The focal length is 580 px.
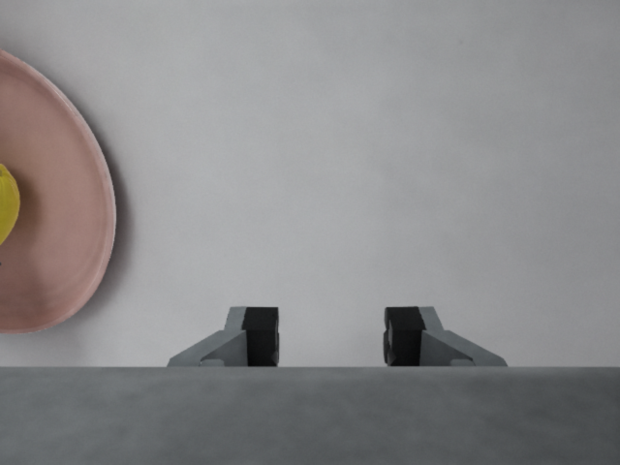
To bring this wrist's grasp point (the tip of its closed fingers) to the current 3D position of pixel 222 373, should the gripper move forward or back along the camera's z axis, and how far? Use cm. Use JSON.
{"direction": "back", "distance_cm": 5.7}

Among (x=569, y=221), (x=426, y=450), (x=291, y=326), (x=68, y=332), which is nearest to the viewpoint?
(x=426, y=450)

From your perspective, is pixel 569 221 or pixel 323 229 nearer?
pixel 569 221

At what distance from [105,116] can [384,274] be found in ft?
0.649

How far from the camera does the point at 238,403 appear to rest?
11.4 centimetres

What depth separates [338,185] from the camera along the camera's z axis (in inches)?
13.46

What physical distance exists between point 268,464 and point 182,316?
30.7 cm

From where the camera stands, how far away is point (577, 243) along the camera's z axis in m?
0.325

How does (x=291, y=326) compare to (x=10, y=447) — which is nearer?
(x=10, y=447)

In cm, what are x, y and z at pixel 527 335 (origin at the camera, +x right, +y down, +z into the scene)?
(13.1, 6.2, 35.0)

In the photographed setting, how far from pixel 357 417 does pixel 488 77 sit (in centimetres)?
24.3

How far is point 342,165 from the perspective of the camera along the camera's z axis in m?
0.337

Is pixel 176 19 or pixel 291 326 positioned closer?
pixel 176 19

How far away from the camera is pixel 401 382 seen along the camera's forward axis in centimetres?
12.1

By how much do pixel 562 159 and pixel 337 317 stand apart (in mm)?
162

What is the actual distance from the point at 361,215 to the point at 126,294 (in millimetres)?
174

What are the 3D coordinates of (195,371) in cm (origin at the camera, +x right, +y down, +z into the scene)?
(-2.5, 3.0, 12.6)

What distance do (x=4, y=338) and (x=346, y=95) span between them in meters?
0.314

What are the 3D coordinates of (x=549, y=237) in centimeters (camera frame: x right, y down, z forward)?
(13.6, 0.3, 32.7)

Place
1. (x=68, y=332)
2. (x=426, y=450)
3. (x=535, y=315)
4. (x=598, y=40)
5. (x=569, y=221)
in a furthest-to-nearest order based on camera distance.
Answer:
1. (x=68, y=332)
2. (x=535, y=315)
3. (x=569, y=221)
4. (x=598, y=40)
5. (x=426, y=450)

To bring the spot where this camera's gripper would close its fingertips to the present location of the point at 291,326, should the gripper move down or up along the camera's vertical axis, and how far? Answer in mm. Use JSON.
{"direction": "down", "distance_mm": 33}

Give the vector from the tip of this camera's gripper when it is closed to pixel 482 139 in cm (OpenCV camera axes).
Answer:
(8.8, -8.0, 13.5)

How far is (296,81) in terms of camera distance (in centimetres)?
32.7

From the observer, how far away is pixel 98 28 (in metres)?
0.339

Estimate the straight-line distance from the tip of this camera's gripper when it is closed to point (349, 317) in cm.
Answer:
19.1

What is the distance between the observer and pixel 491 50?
0.301 m

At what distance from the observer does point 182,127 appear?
34.9cm
